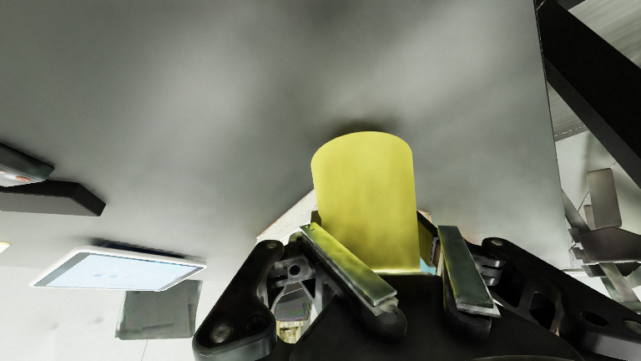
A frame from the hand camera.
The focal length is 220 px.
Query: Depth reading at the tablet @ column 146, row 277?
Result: 0.534 meters
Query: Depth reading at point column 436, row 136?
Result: 0.180 meters
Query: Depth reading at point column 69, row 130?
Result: 0.170 meters
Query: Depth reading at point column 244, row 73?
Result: 0.130 meters
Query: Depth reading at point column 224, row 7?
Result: 0.102 meters
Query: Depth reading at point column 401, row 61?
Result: 0.125 meters
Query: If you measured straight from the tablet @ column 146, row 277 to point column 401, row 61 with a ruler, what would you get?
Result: 0.686 meters
